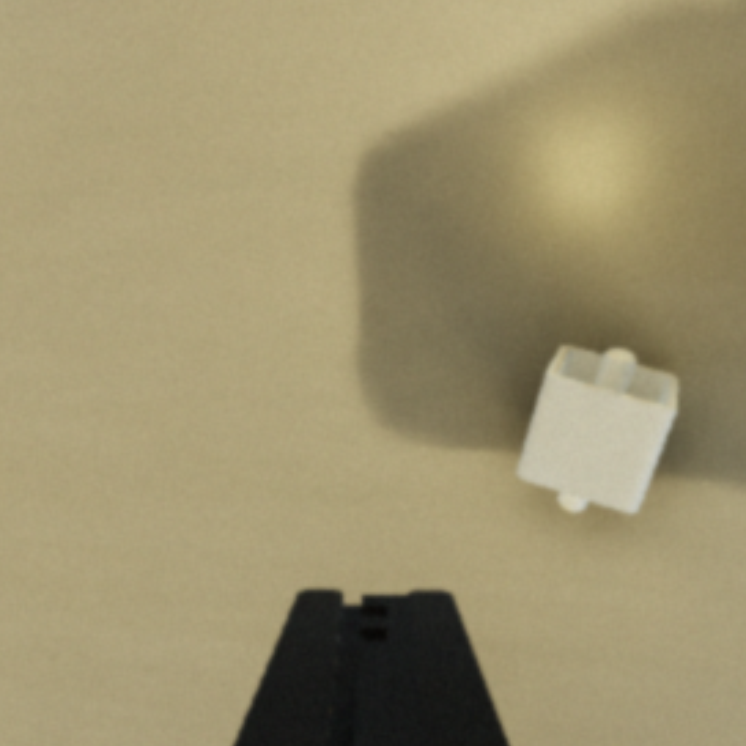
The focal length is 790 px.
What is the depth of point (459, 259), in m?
0.126
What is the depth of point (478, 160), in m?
0.119
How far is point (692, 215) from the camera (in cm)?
11.3
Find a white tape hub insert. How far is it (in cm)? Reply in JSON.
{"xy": [588, 448], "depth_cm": 11.1}
